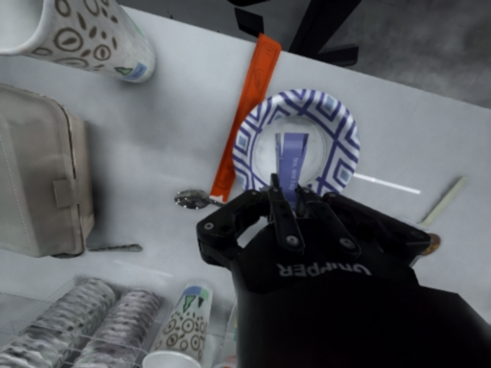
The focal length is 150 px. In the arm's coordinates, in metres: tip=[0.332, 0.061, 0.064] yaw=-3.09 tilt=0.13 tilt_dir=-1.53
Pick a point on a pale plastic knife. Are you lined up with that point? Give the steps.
Pale plastic knife: at (442, 203)
Where the gripper would land: (274, 169)
Error right in the picture ~ 0.262 m
Error up in the picture ~ -0.046 m
Picture right, in the arm's axes = (cos(yaw), sin(yaw)) = (cos(-3.09), sin(-3.09)) = (-0.999, -0.052)
Picture up, in the arm's axes = (-sin(yaw), cos(yaw)) = (0.052, -0.999)
Move = error right * picture right + error up * picture up = 0.262 * (-0.999, -0.052) + (-0.046) * (0.052, -0.999) = (-0.264, 0.032) m
Target = tip + move = (0.332, 0.061) + (-0.264, 0.032) = (0.068, 0.093) m
Length of the move = sqrt((-0.264)**2 + 0.032**2) = 0.266 m
Lined up (within 0.02 m)? 0.266 >= 0.02, so no
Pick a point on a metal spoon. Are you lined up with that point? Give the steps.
Metal spoon: at (200, 199)
Where the gripper would land: (274, 169)
Error right in the picture ~ -0.116 m
Error up in the picture ~ -0.056 m
Picture right, in the arm's axes = (cos(yaw), sin(yaw)) = (cos(-3.09), sin(-3.09)) = (-0.999, -0.052)
Picture up, in the arm's axes = (-sin(yaw), cos(yaw)) = (0.052, -0.999)
Move = error right * picture right + error up * picture up = -0.116 * (-0.999, -0.052) + (-0.056) * (0.052, -0.999) = (0.113, 0.062) m
Target = tip + move = (0.332, 0.061) + (0.113, 0.062) = (0.445, 0.123) m
Length of the move = sqrt(0.113**2 + 0.062**2) = 0.129 m
Lined up (within 0.02 m)? 0.129 >= 0.02, so no
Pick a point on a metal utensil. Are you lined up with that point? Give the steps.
Metal utensil: at (133, 246)
Where the gripper would land: (274, 169)
Error right in the picture ~ -0.255 m
Error up in the picture ~ -0.161 m
Picture right, in the arm's axes = (cos(yaw), sin(yaw)) = (cos(-3.09), sin(-3.09)) = (-0.999, -0.052)
Picture up, in the arm's axes = (-sin(yaw), cos(yaw)) = (0.052, -0.999)
Move = error right * picture right + error up * picture up = -0.255 * (-0.999, -0.052) + (-0.161) * (0.052, -0.999) = (0.246, 0.174) m
Target = tip + move = (0.332, 0.061) + (0.246, 0.174) = (0.578, 0.235) m
Length of the move = sqrt(0.246**2 + 0.174**2) = 0.301 m
Lined up (within 0.02 m)? 0.301 >= 0.02, so no
